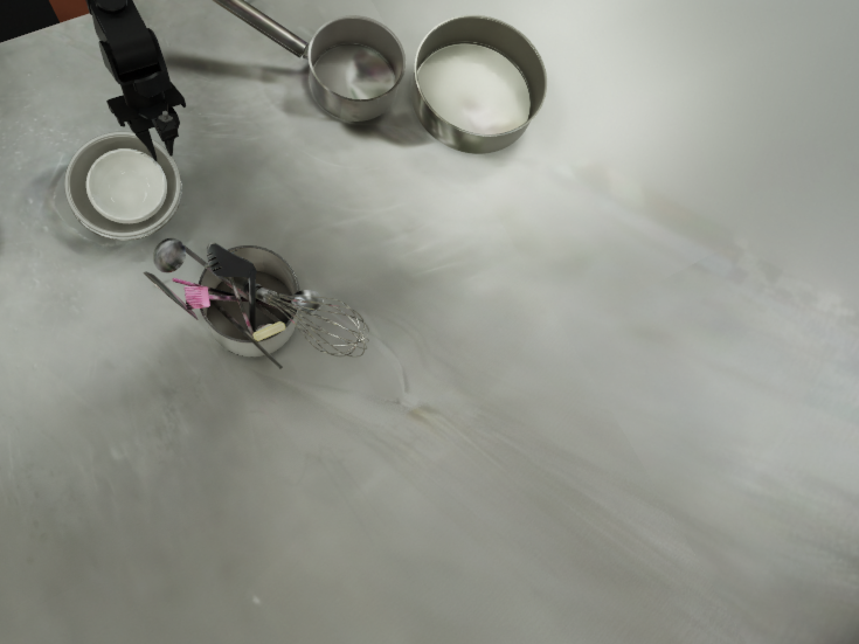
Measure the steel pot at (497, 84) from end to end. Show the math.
Actual size: about 26.0 cm
Opposite edges: (445, 146), (506, 23)
Size in the image = sqrt((506 - 445)^2 + (146 - 23)^2) = 137 px
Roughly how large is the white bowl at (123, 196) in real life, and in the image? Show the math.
Actual size: about 12.2 cm
Opposite edges: (86, 185), (166, 185)
Size in the image = 166 - 86 = 80 px
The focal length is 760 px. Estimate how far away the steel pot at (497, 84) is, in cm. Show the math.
Depth = focal length * actual size / size in the image = 760 * 26.0 / 137 = 144.2 cm
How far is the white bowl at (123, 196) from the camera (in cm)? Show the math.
Depth = focal length * actual size / size in the image = 760 * 12.2 / 80 = 115.9 cm
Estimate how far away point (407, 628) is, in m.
1.17
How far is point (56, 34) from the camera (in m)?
1.34
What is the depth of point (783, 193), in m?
1.48
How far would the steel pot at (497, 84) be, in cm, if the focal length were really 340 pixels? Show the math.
Depth = focal length * actual size / size in the image = 340 * 26.0 / 137 = 64.5 cm
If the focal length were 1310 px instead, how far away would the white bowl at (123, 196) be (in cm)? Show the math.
Depth = focal length * actual size / size in the image = 1310 * 12.2 / 80 = 199.8 cm
